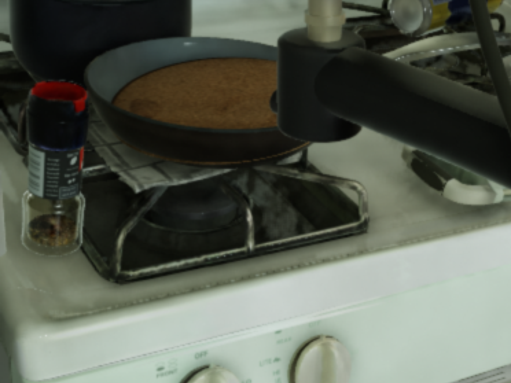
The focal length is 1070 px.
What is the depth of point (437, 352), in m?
0.849
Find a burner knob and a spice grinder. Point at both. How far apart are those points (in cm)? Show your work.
Burner knob: pixel (313, 358), depth ≈ 76.7 cm
Spice grinder: pixel (62, 232), depth ≈ 74.8 cm
Gap across the image ≈ 19.8 cm
Depth gap = 76.7 − 74.8 = 1.9 cm
Distance = √(gap across the image² + depth gap²) = √(19.8² + 1.9²) = 19.9 cm
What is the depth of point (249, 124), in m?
0.833
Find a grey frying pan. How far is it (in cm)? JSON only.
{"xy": [135, 129], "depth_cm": 78.5}
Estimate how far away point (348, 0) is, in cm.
132.5
